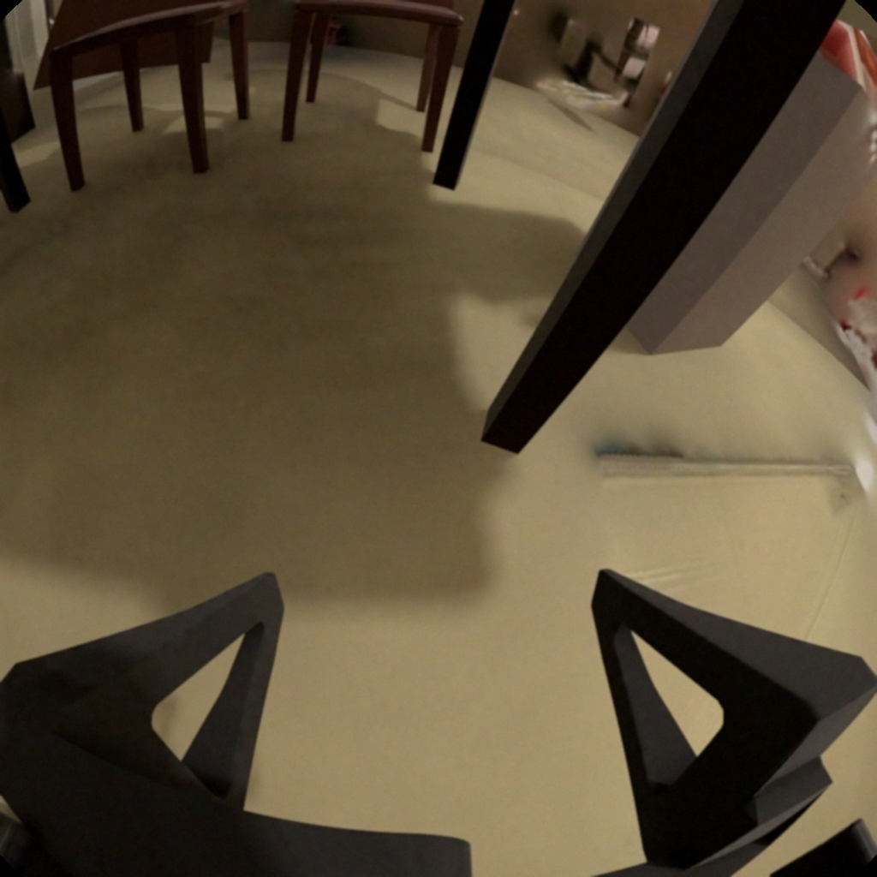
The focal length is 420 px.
Distance and direction, both horizontal and vertical, from the gripper's aim to the surface at column 671, row 129?
A: 0.162 m right, 0.209 m up
B: 0.162 m left, 0.209 m down
C: 0.162 m left, 0.209 m up
D: 0.162 m right, 0.209 m down
A
Quick one: lateral offset from the jaws to the surface at column 747, row 111?
A: 0.209 m right
B: 0.209 m left
A
does the gripper need to shift right to line up with the surface at column 563, row 390
A: No
B: Yes
B
What's the remaining forward stroke to the surface at column 747, row 111?
A: 0.141 m
B: 0.213 m
A
